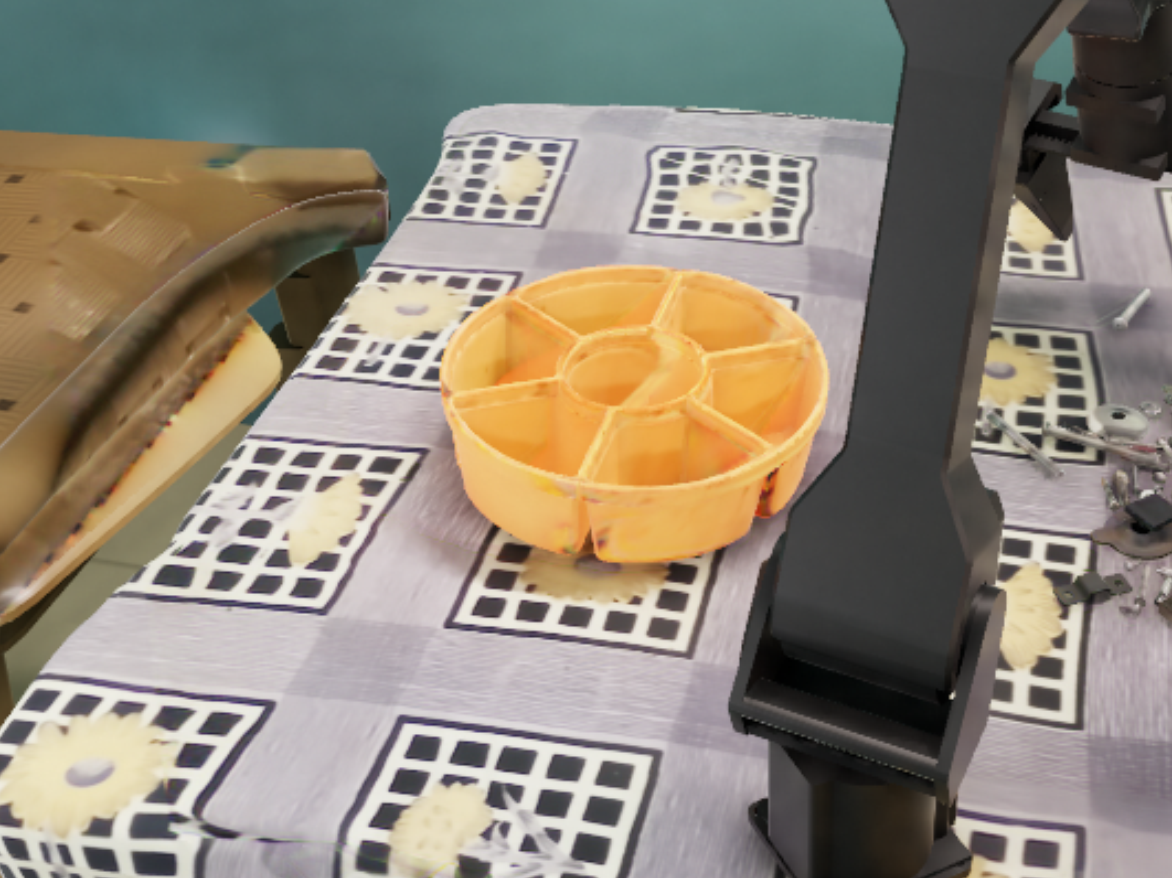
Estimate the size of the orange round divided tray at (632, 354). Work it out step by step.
Real size ≈ 18.8 cm
Opposite edges: (445, 413), (824, 413)
Size in pixels = 824 − 445 = 379 px
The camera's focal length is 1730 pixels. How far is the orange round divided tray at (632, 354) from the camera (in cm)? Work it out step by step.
Distance = focal length × real size ÷ size in pixels = 1730 × 18.8 ÷ 379 = 85.8 cm
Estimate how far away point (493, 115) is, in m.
1.28
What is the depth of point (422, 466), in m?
0.90
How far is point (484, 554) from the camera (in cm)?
83.9
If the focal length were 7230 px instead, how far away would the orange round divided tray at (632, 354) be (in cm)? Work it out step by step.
Distance = focal length × real size ÷ size in pixels = 7230 × 18.8 ÷ 379 = 358.6 cm
